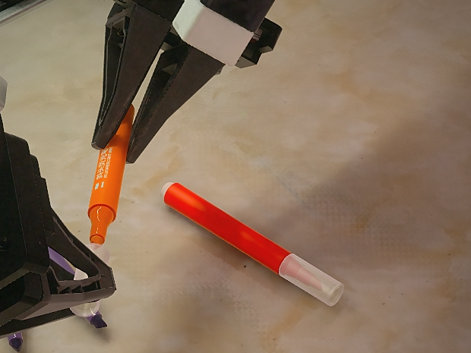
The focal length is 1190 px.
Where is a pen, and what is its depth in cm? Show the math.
Position in the image: (216, 222)
Endpoints: (217, 236), (230, 215)
Size in the image = √((230 − 217)² + (236 − 215)²) = 25 px
True size ≈ 1.5 cm
Distance = focal length × true size ÷ size in the image = 1190 × 1.5 ÷ 25 = 71.4 cm
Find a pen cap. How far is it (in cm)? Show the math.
Position in the image: (319, 288)
Endpoints: (282, 261), (340, 297)
Size in the image = √((340 − 282)² + (297 − 261)²) = 68 px
True size ≈ 3.9 cm
Distance = focal length × true size ÷ size in the image = 1190 × 3.9 ÷ 68 = 68.2 cm
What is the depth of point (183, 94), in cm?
64.4
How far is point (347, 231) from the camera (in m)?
0.736
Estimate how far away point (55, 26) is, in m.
0.907
